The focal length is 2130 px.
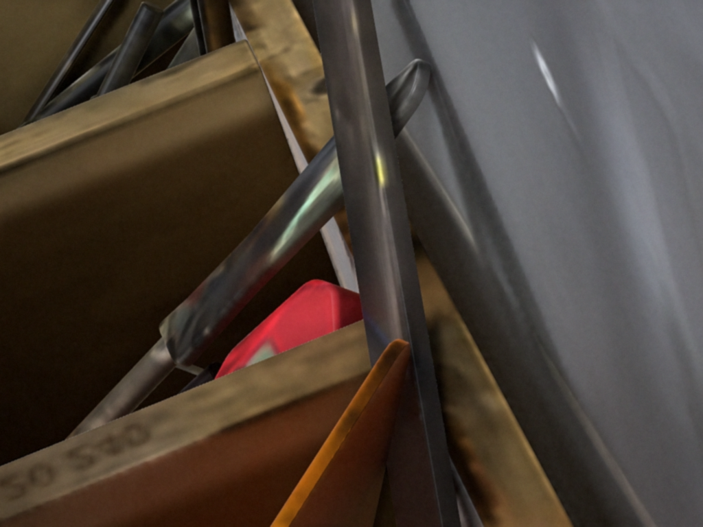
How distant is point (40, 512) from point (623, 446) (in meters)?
0.117

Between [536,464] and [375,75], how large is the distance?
0.079m

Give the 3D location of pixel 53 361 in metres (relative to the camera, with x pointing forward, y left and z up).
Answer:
(0.549, 0.077, -0.025)

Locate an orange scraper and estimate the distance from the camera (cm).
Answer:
(331,488), 37.8 cm

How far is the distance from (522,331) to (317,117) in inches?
3.11

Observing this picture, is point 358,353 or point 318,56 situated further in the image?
point 318,56

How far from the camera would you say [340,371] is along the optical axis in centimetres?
42.4

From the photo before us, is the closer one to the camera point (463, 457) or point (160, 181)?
point (463, 457)

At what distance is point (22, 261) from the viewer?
1.735ft

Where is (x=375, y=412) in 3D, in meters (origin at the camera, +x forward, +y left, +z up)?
(0.388, -0.004, -0.027)

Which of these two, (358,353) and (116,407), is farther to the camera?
(116,407)

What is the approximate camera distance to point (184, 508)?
0.430 meters

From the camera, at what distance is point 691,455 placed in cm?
32.7

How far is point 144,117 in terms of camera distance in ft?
1.690

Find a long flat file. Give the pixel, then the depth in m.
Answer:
[366,157], 0.408 m

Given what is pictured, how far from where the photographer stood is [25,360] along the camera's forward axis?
54.6 centimetres

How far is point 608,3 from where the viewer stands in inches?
10.28

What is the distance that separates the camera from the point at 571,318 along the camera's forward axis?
381 millimetres

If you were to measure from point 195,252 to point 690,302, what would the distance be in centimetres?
27.0
